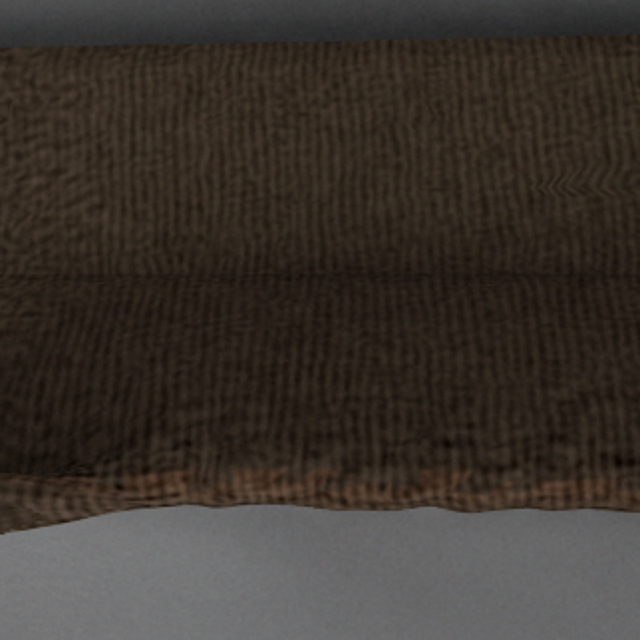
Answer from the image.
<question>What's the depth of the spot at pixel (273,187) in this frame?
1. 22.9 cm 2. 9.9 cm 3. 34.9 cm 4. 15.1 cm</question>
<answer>1</answer>
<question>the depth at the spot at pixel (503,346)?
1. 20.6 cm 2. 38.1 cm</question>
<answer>1</answer>
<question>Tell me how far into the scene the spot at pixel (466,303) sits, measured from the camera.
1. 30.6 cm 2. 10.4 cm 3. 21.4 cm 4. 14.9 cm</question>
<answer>3</answer>
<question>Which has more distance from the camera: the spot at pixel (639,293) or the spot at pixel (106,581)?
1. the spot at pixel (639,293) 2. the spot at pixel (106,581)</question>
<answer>2</answer>
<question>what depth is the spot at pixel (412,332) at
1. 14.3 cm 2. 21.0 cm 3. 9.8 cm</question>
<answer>2</answer>
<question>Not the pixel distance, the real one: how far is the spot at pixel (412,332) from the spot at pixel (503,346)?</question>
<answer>1.4 cm.</answer>
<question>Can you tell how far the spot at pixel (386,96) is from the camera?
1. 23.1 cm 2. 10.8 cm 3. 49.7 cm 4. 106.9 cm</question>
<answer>1</answer>
